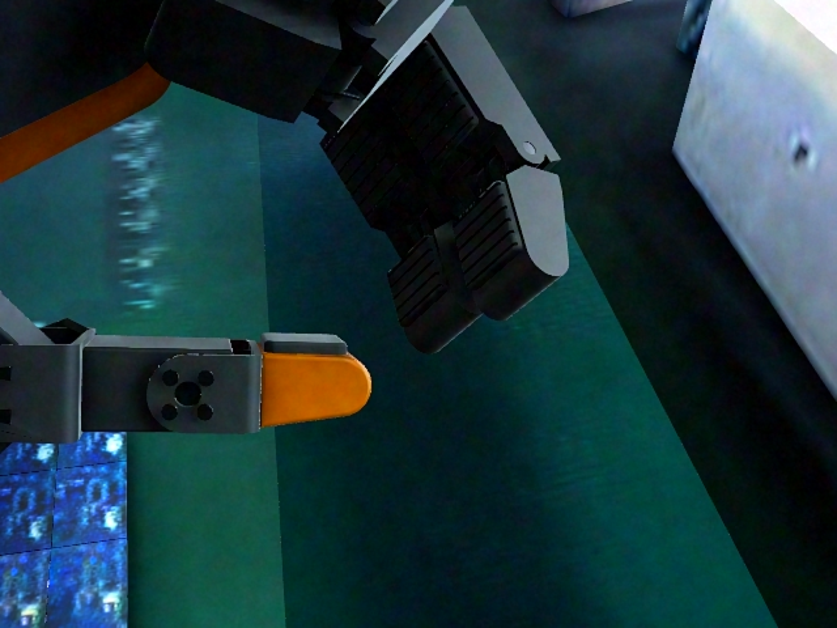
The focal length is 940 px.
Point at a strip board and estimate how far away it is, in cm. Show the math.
Location: (75, 513)
Opposite edges: (54, 504), (126, 504)
Apparent size = 126 - 54 = 72 px
Real size ~ 2.8 cm
Depth = focal length * real size / apparent size = 940 * 2.8 / 72 = 36.6 cm
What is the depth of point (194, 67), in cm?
17.7
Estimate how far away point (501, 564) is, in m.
0.38
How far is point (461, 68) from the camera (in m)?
0.24
